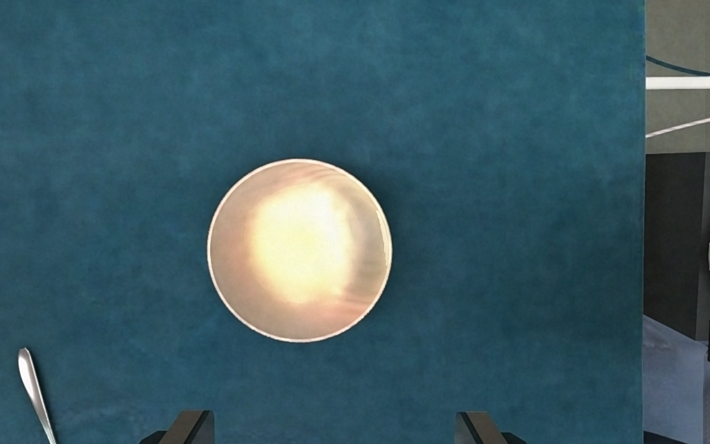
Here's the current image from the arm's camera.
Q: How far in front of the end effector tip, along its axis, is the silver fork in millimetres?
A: 300 mm
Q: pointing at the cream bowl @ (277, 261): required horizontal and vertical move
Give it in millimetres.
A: Left 44 mm, up 6 mm
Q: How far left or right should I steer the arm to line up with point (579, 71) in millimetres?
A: Right 172 mm
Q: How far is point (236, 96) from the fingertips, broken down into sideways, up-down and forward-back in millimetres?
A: Left 72 mm, up 123 mm, forward 299 mm
